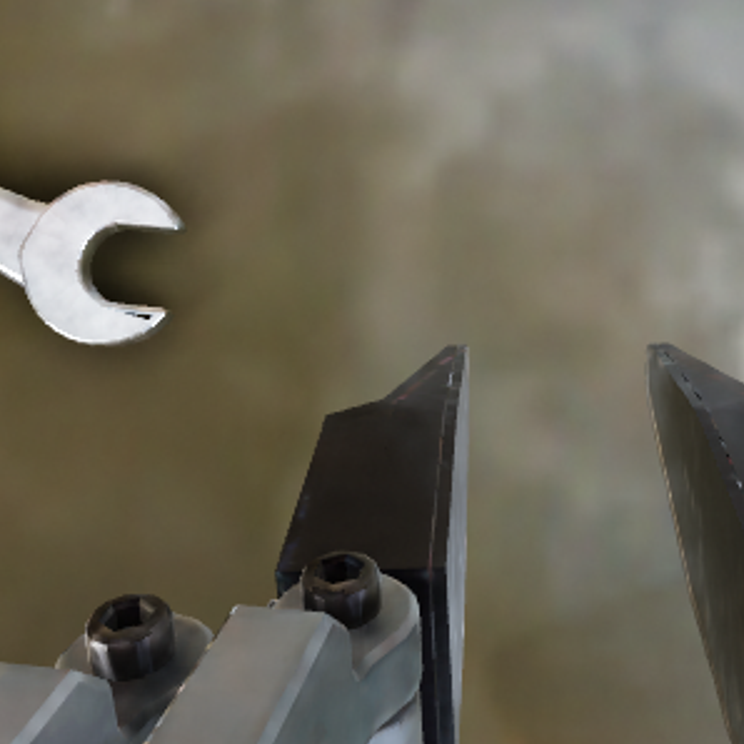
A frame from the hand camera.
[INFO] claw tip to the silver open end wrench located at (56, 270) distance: 13 centimetres
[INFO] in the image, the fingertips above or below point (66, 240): below
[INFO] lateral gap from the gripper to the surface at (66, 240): left: 9 centimetres
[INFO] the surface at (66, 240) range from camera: 22 centimetres
